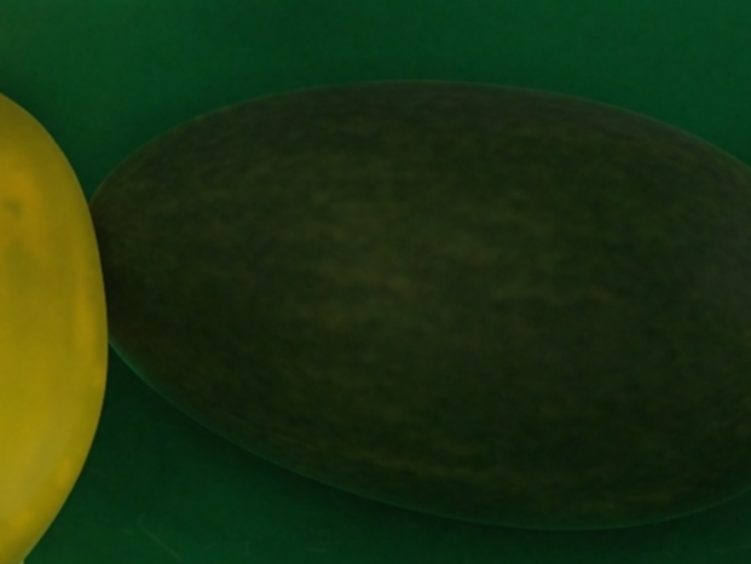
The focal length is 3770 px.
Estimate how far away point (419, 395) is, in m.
0.459
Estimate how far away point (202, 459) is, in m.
0.499
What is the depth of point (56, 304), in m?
0.458
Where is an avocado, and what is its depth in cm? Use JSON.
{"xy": [437, 242], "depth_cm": 45.7}
